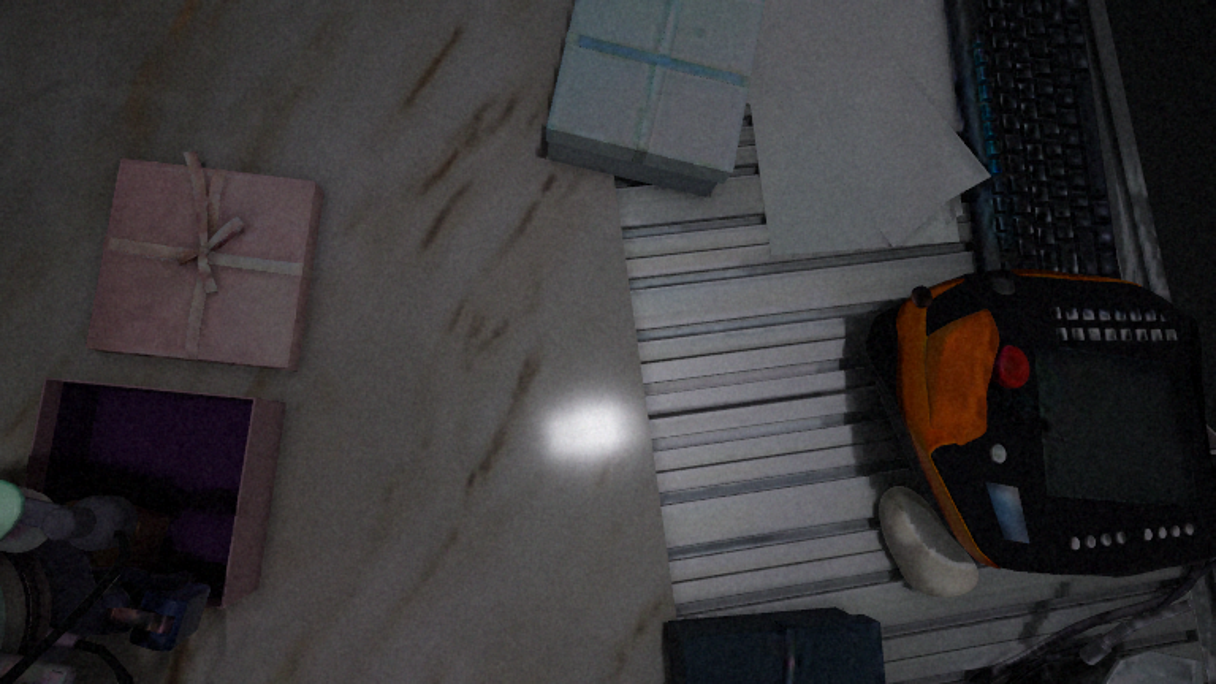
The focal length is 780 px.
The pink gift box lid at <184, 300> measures 15.4 centimetres across.
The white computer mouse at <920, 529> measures 4.8 centimetres across.
